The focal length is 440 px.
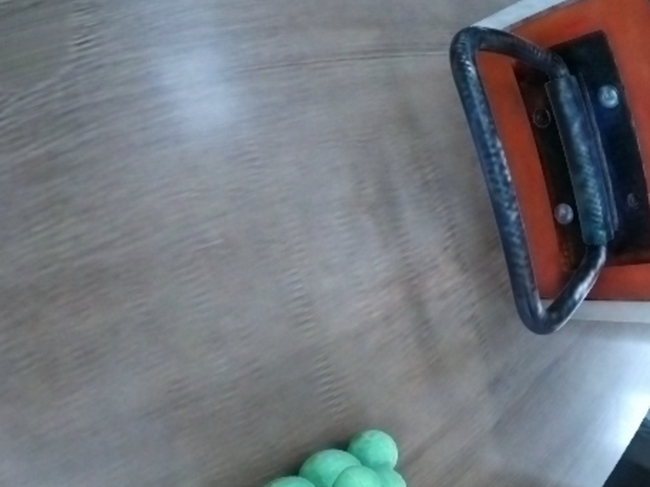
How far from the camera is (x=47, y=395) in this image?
88 millimetres

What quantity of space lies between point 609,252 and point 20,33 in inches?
8.30

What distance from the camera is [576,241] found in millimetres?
160

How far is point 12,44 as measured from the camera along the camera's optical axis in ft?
0.29

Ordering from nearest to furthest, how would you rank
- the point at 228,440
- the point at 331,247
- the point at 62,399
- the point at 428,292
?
the point at 62,399, the point at 228,440, the point at 331,247, the point at 428,292

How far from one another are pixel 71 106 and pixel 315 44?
8.0 cm

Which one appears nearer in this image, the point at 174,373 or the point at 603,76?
the point at 174,373

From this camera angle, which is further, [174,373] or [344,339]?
[344,339]

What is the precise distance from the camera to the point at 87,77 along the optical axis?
0.10 metres

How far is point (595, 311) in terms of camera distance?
0.16 m

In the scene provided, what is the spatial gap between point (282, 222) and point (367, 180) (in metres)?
0.04

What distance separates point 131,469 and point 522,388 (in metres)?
0.17

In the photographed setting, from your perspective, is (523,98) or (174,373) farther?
(523,98)

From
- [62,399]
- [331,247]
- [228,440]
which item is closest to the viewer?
[62,399]

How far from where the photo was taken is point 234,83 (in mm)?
121

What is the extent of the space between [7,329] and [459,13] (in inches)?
8.47

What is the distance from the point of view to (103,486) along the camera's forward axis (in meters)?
0.09

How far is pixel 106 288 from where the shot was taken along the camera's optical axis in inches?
3.90

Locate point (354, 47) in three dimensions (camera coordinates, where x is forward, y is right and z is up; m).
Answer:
(0.146, 0.011, 0.070)

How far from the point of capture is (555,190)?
0.16m

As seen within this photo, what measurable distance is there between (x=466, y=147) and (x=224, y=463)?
14.8cm

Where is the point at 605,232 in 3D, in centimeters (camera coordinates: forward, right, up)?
(14.1, 10.5, 0.5)

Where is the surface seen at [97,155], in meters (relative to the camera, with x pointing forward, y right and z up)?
(0.100, -0.057, 0.023)
